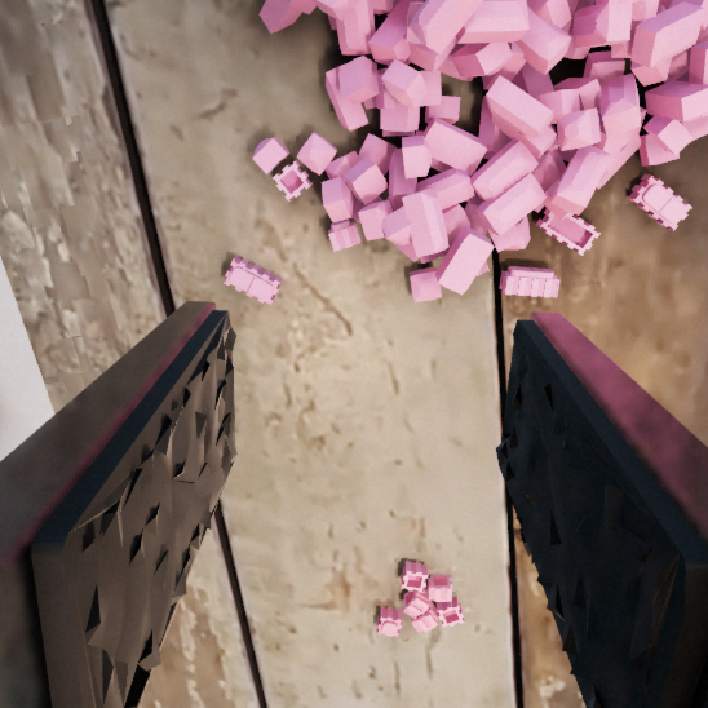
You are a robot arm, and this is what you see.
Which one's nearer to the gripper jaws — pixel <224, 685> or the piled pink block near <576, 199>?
The piled pink block near <576, 199>.

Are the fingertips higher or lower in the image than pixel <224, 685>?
Higher.

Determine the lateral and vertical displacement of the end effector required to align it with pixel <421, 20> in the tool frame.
Right by 11 mm / up by 54 mm.

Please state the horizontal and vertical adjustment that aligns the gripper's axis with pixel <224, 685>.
Left by 55 mm / down by 168 mm.

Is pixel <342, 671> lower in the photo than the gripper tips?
Yes.

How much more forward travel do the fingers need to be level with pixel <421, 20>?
77 mm.

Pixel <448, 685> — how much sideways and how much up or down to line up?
Right by 30 mm / down by 165 mm.

